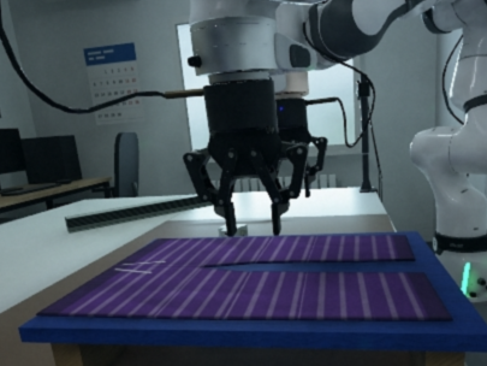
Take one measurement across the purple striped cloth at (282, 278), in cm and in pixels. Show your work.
Physical size ~ 49.4 cm
Edges: (92, 278), (428, 278)
Apparent size = 428 - 92 = 336 px
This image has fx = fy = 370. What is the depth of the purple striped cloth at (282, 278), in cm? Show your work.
Distance from the camera = focal length * physical size / apparent size = 370 * 49.4 / 336 = 54.4 cm
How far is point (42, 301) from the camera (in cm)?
76.4
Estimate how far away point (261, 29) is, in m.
0.349
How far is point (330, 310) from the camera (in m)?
0.427
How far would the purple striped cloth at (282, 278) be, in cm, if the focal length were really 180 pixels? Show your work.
Distance from the camera = focal length * physical size / apparent size = 180 * 49.4 / 336 = 26.5 cm
